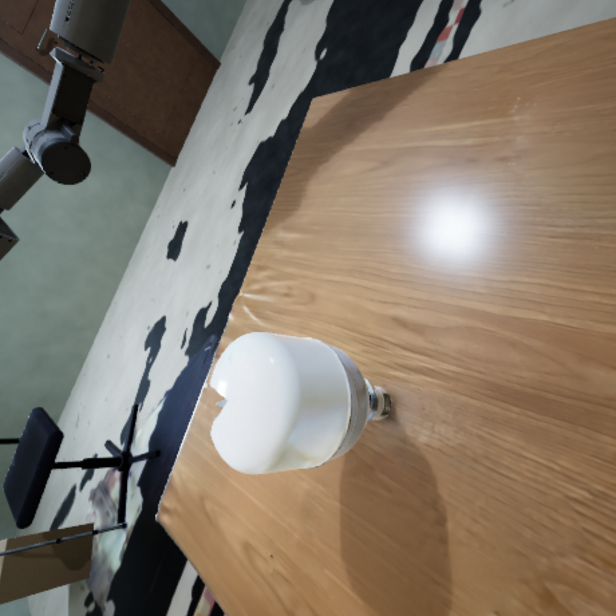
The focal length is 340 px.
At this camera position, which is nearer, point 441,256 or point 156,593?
point 441,256

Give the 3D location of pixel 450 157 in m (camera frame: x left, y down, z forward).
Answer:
(-0.158, -0.168, 0.375)

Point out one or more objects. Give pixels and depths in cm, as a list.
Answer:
- white led bulb (296, 394): 19.8 cm

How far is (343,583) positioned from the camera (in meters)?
0.32

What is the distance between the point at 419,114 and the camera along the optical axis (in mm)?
416

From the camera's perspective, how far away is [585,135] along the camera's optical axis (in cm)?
30.3

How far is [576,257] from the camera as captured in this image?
0.927 feet

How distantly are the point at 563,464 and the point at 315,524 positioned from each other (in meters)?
0.23

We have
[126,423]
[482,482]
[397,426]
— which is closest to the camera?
[482,482]

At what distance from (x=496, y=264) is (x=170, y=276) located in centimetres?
221.5

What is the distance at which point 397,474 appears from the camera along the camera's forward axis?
1.042 feet

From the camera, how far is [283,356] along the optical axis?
20.7 cm

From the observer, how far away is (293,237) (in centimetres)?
48.9

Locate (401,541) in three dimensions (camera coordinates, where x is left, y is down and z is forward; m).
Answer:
(-0.081, 0.204, 0.301)

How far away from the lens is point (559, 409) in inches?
10.35

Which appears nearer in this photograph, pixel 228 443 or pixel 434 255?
pixel 228 443

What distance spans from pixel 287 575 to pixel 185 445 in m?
0.23

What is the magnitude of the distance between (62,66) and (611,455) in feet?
2.28
